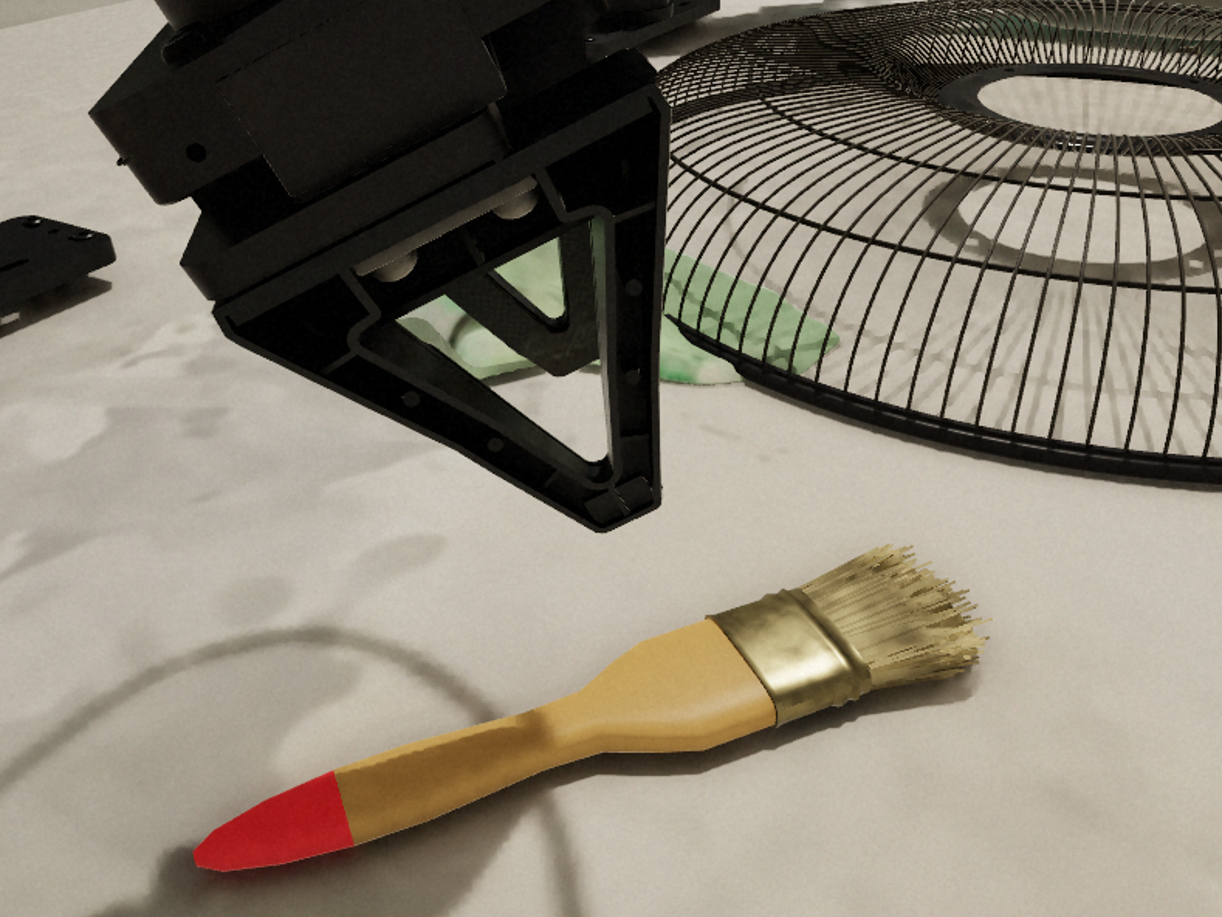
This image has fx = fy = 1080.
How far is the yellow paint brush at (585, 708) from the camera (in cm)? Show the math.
True size: about 18.7 cm
Edge pixels: (252, 807), (966, 596)
Size in the image = sqrt((966 - 252)^2 + (807 - 596)^2) = 745 px
Depth = focal length * true size / size in the image = 1080 * 18.7 / 745 = 27.1 cm
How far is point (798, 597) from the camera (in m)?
0.299
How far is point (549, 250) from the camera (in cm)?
49.2
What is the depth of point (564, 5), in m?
0.163
